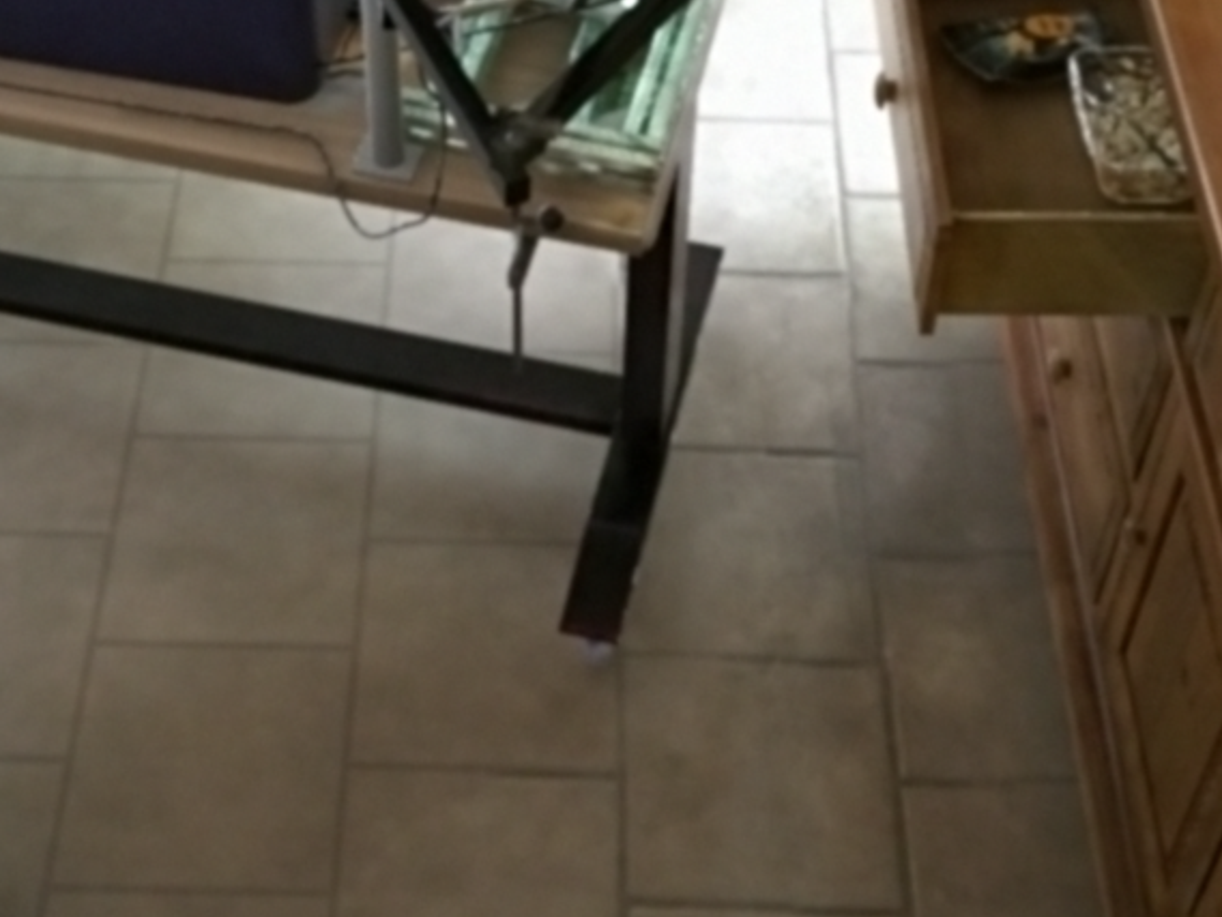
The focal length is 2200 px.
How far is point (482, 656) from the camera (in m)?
2.566
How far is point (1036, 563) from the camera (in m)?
2.671
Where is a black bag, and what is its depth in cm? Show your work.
Pixel: (1012, 52)
Endpoints: (958, 56), (1110, 41)
Apparent span = √((1110 − 958)² + (56 − 41)²) = 153 px
Physical span ≈ 16.1 cm
Depth = focal length × physical span ÷ apparent span = 2200 × 16.1 ÷ 153 = 231.5 cm
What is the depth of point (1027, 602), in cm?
263.1
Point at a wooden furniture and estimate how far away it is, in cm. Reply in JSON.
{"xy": [1081, 402], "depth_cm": 250.0}
